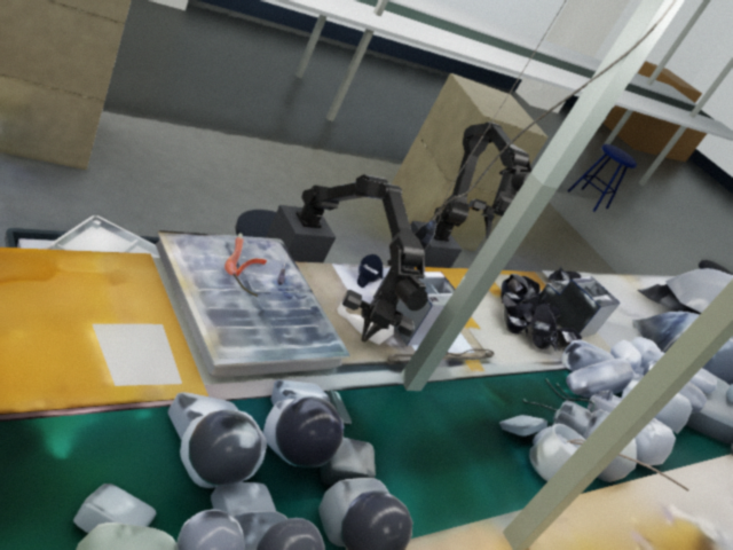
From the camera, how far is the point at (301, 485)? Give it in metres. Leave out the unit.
1.39
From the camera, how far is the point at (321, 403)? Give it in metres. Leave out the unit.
1.35
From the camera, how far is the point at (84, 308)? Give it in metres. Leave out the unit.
1.49
